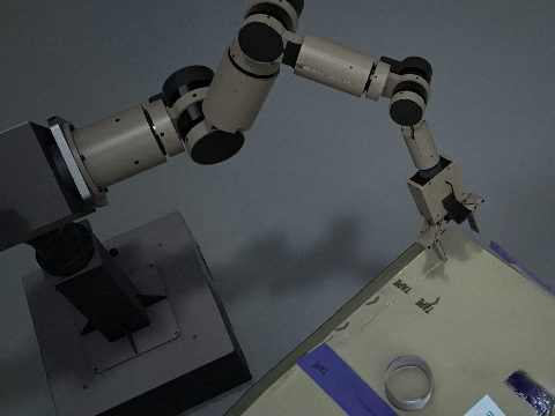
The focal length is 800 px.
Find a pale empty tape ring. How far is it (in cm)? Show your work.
Position in the image: (412, 406)
Edges: (409, 355), (409, 411)
Size in pixels = 411 - 355 = 56 px
Physical size ≈ 9.6 cm
Distance from the camera = focal length * physical size / size in pixels = 800 * 9.6 / 56 = 137.1 cm
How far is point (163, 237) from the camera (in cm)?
238.0
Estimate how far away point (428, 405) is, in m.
1.414
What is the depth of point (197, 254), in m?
2.351
